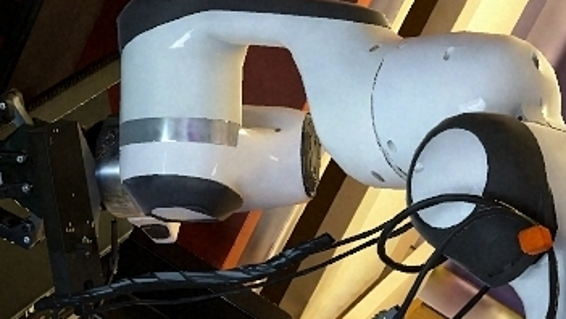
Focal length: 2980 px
Can you tell me which is farther away, the point at <381, 120> or the point at <331, 211>?
The point at <331, 211> is the more distant one.
How far is the point at <315, 149> from me, looking through this camera? I need it in m. A rough figure will do.
It's about 2.4 meters away.
Which is closest to the camera between the point at <186, 182> and the point at <118, 92>?
The point at <186, 182> is closer.
From this vantage point, how far off is the point at <520, 86>? I need it in m. A rough figure will do.
Looks like 2.1 meters.
